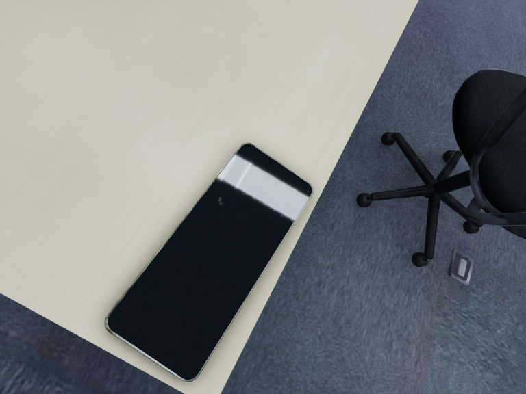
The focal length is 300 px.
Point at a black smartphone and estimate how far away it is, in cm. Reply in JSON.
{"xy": [203, 273], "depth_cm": 20.1}
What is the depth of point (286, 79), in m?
0.27
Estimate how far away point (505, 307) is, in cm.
114.0
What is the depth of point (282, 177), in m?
0.23
